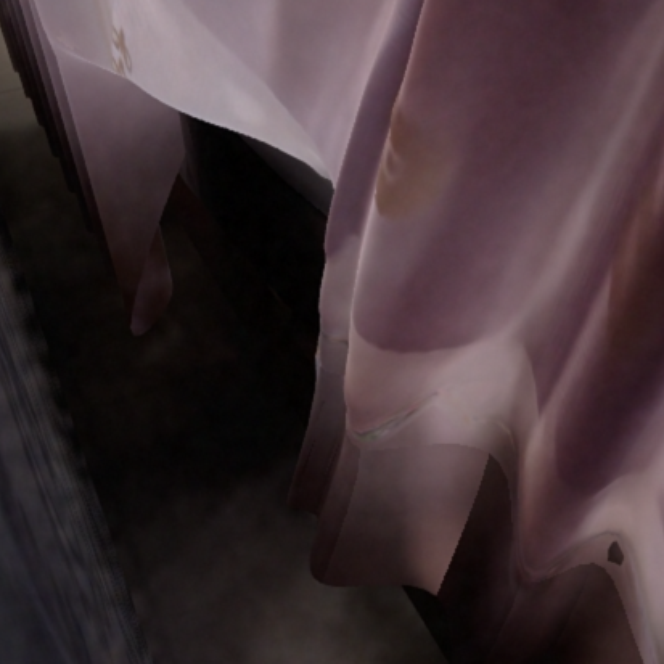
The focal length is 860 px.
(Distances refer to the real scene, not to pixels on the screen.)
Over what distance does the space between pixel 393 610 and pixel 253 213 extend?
0.501 metres

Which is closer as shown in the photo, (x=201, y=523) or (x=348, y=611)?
(x=348, y=611)

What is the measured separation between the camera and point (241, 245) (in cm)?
102.9

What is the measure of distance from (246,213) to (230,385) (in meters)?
0.436

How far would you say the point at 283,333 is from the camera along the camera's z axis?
39.84 inches

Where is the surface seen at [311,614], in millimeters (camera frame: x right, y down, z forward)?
(-25, 341, 1033)

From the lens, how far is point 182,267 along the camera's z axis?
1.576 meters

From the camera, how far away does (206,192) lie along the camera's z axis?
108.4 cm

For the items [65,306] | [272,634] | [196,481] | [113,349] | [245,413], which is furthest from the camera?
[65,306]

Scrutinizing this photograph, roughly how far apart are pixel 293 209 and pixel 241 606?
505 mm

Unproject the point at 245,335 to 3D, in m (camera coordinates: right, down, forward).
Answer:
(-0.144, 0.005, 1.426)

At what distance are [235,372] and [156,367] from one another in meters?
0.129

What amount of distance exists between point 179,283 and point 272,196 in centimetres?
70.6

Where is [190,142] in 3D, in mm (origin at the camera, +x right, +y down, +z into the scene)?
(-175, -234, 1068)

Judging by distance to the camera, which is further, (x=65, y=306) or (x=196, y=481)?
(x=65, y=306)

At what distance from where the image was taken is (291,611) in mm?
1038

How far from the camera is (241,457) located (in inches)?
48.30

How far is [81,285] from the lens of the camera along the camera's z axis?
5.090ft

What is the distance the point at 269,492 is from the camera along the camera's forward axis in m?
1.176

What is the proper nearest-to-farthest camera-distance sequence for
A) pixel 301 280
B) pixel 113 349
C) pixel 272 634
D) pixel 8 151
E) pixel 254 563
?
pixel 301 280
pixel 272 634
pixel 254 563
pixel 113 349
pixel 8 151

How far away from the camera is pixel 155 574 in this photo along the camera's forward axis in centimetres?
108.8

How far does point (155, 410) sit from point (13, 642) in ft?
3.912

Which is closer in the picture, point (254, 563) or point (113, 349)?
point (254, 563)
